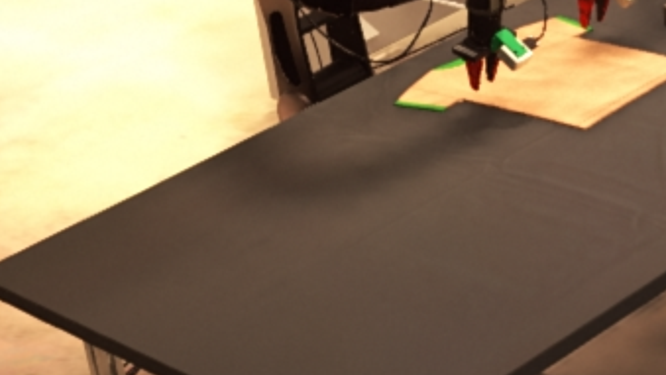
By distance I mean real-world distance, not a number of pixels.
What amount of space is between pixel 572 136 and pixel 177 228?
2.116 ft

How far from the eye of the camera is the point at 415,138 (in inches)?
132.13

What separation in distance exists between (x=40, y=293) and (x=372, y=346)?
0.57 meters

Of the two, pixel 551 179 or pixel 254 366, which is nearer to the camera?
pixel 254 366

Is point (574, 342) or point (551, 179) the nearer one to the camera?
point (574, 342)

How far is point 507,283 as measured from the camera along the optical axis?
2867 mm

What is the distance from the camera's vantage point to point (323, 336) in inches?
110.73

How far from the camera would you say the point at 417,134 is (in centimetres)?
336.9

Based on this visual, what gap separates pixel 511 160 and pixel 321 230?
13.41 inches

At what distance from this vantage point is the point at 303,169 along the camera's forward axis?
3.31 m

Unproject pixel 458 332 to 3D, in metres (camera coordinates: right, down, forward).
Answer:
(0.169, 0.196, 2.765)

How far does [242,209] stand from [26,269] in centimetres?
34.6

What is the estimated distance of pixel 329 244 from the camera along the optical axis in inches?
120.47

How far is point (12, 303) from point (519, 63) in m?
0.89

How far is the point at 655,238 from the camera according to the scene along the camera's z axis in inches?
114.94

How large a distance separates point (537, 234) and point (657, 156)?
29.2 cm

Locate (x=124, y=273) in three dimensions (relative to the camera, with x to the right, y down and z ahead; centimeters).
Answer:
(-31.1, 12.9, 307.6)

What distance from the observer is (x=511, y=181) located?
10.357ft

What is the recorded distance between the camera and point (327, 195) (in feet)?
10.54

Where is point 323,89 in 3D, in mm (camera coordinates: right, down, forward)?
(-19, -187, 3917)
